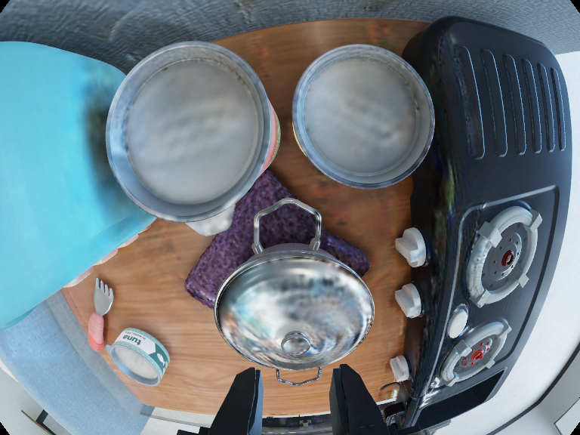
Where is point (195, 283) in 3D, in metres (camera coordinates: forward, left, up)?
(0.175, 0.073, -0.051)

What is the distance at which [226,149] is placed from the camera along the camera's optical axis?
8.3 cm

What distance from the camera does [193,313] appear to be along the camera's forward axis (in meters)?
0.20

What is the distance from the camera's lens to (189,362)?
220mm

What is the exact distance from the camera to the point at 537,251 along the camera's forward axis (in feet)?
0.44

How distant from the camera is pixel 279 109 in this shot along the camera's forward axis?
14.7 cm

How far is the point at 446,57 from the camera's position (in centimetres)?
9.6

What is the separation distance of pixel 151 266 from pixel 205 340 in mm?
90

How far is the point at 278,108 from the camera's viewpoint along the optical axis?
147 millimetres

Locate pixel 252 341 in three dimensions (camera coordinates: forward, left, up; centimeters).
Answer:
(13.4, 2.3, -7.6)

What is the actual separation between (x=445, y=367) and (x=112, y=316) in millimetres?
344

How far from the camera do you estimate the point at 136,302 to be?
0.20 metres

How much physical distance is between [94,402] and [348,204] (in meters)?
0.51

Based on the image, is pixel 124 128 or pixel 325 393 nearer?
pixel 124 128

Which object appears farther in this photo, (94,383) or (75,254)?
(94,383)

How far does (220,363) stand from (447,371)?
227mm

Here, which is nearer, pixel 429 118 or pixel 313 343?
pixel 429 118
